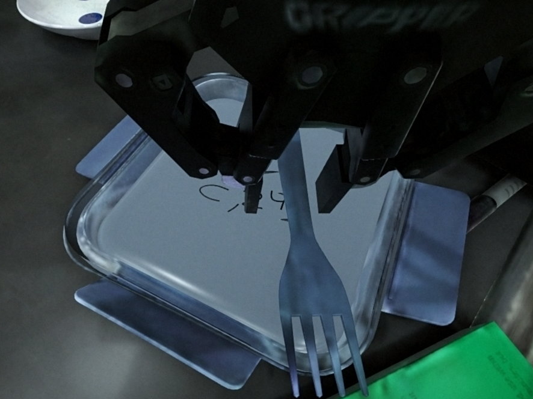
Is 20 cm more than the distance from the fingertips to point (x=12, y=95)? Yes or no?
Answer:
no
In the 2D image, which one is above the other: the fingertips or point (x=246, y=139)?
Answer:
point (x=246, y=139)
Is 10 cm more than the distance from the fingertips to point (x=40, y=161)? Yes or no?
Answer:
no
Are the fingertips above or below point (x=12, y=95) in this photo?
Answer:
below
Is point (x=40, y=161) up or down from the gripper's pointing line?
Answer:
up
